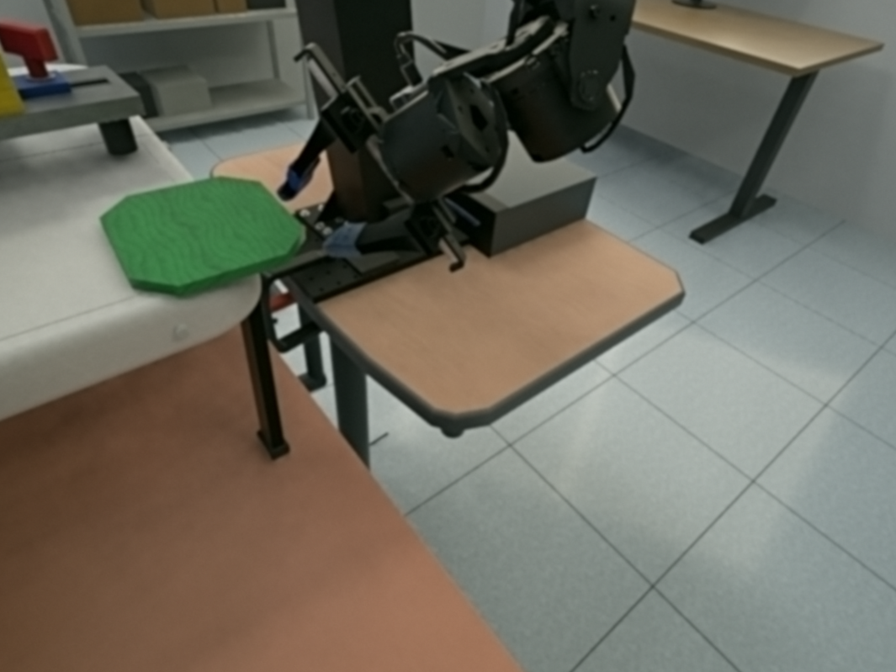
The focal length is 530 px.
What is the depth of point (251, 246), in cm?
37.4
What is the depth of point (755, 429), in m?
1.534
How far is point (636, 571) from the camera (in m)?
1.200
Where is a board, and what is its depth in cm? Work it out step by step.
Position in the image: (229, 225)
Endpoints: (117, 258), (284, 206)
Span in pixels = √((284 − 117)² + (258 − 206)²) = 175 px
Real span ≈ 12.1 cm
Depth = focal length × real span / span in pixels = 530 × 12.1 / 175 = 36.6 cm
